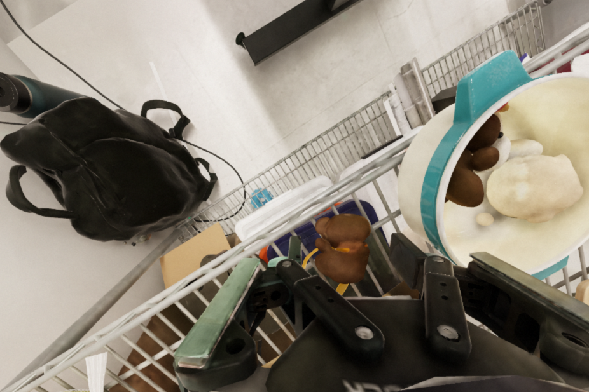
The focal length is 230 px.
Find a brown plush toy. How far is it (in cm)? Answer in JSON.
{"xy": [342, 258], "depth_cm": 17.1}
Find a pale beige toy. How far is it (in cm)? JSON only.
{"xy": [525, 180], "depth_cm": 16.7}
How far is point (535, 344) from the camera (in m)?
0.093
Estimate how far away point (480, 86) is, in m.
0.120
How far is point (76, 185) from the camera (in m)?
0.475
